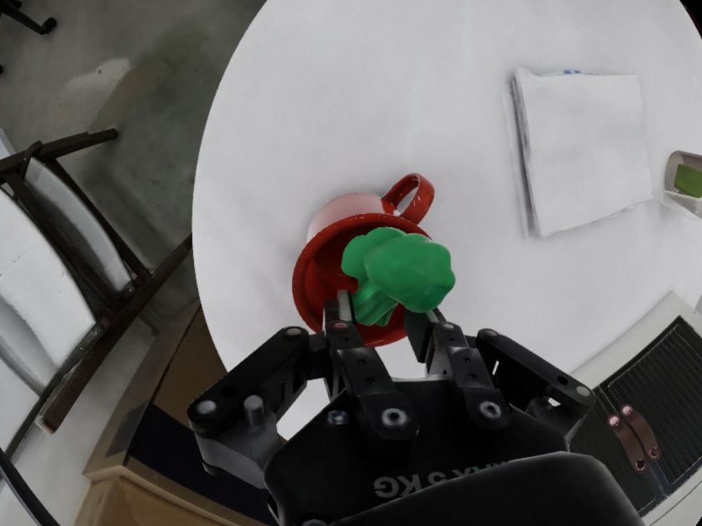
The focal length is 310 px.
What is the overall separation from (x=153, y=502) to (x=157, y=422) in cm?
20.4

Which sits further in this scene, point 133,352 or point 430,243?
point 133,352

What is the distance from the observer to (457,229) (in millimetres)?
258

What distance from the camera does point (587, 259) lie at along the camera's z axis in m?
0.287

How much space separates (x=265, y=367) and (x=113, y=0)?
4.285 ft

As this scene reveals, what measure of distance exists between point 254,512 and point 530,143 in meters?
0.937

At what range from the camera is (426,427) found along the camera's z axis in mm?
73

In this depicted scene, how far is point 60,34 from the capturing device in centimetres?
56.0

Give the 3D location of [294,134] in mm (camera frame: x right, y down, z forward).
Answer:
(-40, -95, 213)

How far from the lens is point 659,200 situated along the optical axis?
0.855ft

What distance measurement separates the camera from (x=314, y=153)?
0.726ft

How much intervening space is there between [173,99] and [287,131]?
87.7 cm

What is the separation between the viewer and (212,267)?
254 mm

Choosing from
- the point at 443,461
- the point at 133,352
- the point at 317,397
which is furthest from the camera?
the point at 133,352

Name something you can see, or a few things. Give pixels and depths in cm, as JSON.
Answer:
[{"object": "transparent jug", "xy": [665, 196], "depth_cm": 22.4}, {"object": "toy broccoli", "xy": [416, 268], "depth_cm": 12.8}, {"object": "chair", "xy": [44, 297], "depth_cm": 45.4}, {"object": "white folded cloth", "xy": [598, 120], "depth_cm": 20.1}]

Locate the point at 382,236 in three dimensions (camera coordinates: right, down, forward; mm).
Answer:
(15, -13, 146)

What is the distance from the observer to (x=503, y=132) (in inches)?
8.78

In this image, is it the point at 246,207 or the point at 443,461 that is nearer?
the point at 443,461
